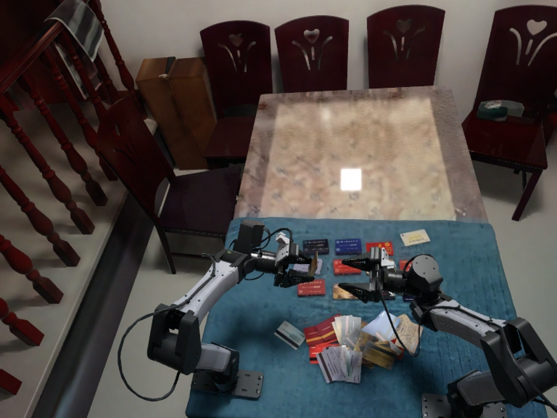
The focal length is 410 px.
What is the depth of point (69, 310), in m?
1.784
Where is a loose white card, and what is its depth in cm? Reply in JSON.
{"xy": [289, 333], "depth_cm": 123.6}
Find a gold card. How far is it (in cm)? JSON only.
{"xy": [385, 357], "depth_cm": 114.9}
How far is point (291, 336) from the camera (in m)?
1.229
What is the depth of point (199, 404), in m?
1.130
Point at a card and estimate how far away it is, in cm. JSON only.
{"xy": [310, 332], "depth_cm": 122.5}
